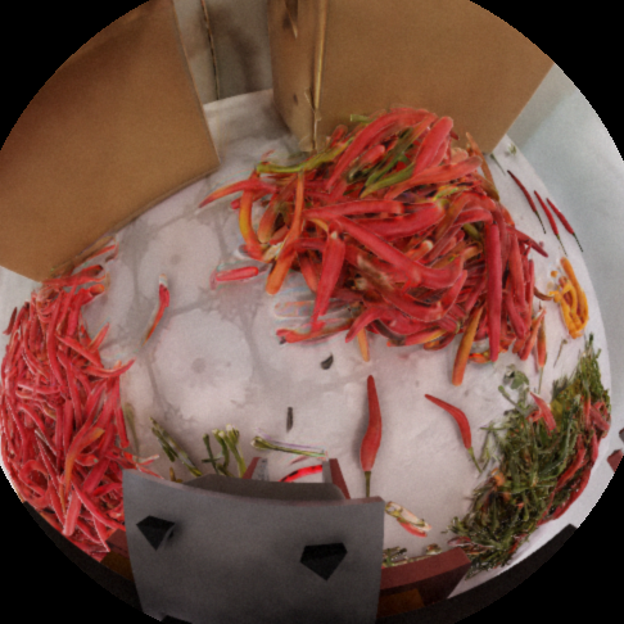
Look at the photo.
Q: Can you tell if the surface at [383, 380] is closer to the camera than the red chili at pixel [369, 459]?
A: nope
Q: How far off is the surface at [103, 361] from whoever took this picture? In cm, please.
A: 14.6 centimeters
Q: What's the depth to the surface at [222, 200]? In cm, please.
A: 18.0 centimeters
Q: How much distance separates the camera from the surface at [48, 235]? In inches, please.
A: 4.7 inches
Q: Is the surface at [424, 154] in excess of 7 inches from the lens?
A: nope
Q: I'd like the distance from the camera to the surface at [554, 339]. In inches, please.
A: 6.3 inches
